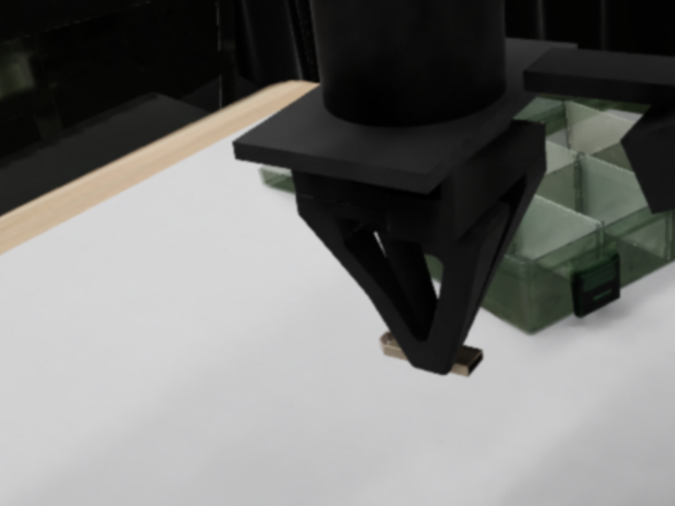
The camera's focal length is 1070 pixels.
> Need depth of the small rectangular block near 472,357 from the camera. A rough figure will do.
~37 centimetres.
> How much distance lies between the small rectangular block near 472,357 and the surface at 117,134, point to point? A rough figure will do.
~120 centimetres.
> What's the distance from my viewpoint to the surface at 393,123? A rough figure will do.
~31 centimetres.
> Which is closer: the surface at 38,183, the surface at 399,106?
The surface at 399,106.
> I'd like the distance from the camera to the surface at 462,27. A rough figure will do.
~30 centimetres.
> Need to know if the surface at 467,76 is further from the camera than the surface at 117,134. True or false?
False.
